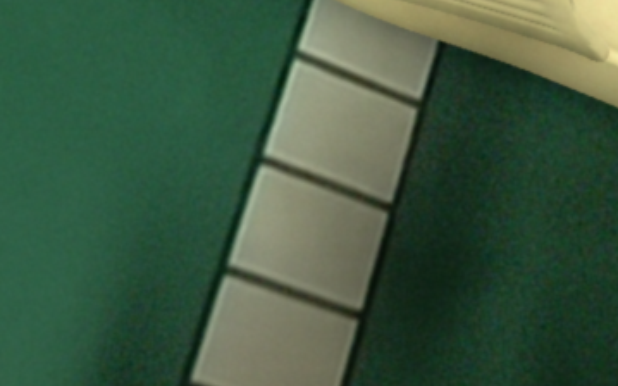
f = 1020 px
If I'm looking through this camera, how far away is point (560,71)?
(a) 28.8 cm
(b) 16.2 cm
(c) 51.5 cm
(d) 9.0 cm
a
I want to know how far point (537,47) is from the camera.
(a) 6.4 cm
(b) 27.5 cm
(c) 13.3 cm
b
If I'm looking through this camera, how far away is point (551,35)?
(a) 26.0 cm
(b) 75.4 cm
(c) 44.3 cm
a
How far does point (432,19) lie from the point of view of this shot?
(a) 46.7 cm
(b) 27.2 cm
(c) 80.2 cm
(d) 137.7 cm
b
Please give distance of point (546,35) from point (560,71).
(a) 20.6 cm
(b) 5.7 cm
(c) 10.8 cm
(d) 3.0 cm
d
